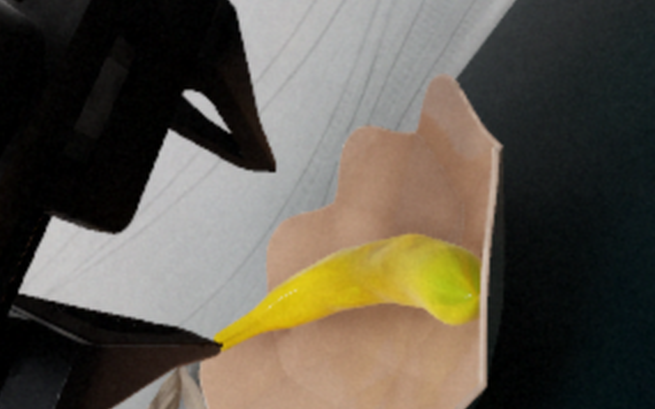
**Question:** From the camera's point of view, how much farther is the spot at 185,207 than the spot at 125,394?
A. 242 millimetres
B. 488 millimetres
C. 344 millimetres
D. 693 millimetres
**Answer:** C. 344 millimetres

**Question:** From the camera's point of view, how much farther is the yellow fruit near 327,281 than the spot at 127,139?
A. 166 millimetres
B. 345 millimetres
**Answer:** A. 166 millimetres

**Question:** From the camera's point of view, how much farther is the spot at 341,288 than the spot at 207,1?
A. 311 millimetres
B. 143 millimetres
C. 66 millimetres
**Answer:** B. 143 millimetres

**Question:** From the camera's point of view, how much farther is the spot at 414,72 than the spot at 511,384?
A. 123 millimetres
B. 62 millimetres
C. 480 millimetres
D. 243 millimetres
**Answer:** D. 243 millimetres

